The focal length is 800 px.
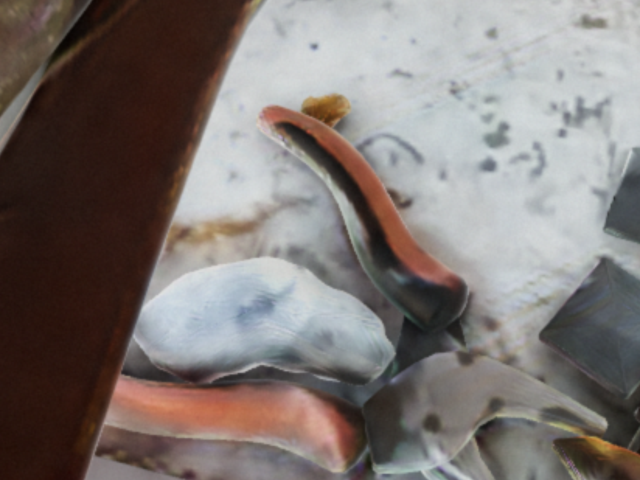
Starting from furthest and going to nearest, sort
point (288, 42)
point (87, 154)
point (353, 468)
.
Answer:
point (288, 42), point (353, 468), point (87, 154)

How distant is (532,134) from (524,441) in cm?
11.1

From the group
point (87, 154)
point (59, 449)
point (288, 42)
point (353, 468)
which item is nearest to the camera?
point (59, 449)

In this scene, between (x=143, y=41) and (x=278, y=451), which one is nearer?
(x=143, y=41)

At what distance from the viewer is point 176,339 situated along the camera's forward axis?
0.774 ft

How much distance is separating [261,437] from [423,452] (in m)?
0.045

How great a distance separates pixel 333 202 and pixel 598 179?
0.295 ft

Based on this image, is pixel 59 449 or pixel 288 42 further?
pixel 288 42

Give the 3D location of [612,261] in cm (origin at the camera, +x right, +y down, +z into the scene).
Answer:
(9.3, 0.7, 25.2)

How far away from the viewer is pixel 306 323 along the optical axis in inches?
9.16

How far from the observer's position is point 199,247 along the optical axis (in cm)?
26.9

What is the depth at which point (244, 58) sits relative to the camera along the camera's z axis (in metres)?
0.311

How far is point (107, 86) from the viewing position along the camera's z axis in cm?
19.5

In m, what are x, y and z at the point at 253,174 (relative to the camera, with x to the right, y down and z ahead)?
(-0.023, -0.022, 0.282)

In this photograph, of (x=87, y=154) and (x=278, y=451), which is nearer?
(x=87, y=154)

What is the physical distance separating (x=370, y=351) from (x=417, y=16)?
5.73 inches

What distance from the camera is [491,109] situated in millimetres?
288

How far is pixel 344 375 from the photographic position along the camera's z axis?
9.16 inches

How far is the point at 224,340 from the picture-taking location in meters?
0.234

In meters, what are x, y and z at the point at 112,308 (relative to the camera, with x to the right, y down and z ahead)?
(-0.047, 0.016, 0.182)

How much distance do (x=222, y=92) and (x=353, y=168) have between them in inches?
2.79

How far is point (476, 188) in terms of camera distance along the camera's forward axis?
27.1 centimetres

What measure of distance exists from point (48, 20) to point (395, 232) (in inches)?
4.45
